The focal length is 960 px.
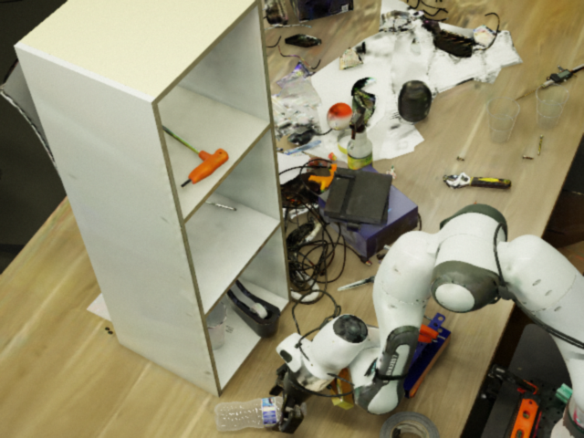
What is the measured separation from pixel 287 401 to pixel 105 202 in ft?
1.927

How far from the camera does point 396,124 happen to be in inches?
107.47

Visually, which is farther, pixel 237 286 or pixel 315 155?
pixel 315 155

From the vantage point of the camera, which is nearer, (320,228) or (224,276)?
(224,276)

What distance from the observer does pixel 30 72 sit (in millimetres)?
1642

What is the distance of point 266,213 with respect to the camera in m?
2.117

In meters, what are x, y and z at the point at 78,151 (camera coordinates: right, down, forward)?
(-0.389, -0.124, 1.744)

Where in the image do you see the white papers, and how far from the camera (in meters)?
(412, 64), 2.895 meters

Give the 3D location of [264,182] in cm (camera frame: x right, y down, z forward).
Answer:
(-5.9, -7.8, 203.5)

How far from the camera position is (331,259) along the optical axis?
2.418 metres

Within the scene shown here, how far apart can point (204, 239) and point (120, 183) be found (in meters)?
0.384

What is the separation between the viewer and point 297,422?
2016 mm

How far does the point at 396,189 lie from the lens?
2.462 metres

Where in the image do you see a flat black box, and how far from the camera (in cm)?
[350,189], 242.9 cm

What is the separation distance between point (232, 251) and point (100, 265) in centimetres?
28.2

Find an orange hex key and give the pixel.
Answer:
(208, 162)

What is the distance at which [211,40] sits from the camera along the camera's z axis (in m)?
1.589

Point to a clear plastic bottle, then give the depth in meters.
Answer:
(224, 417), 2.087 meters

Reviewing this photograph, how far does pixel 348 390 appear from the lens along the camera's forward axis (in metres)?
2.033

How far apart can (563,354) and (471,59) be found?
4.598 feet

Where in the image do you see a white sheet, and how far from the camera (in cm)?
(389, 135), 270.3 cm

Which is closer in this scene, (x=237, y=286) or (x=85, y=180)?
(x=85, y=180)
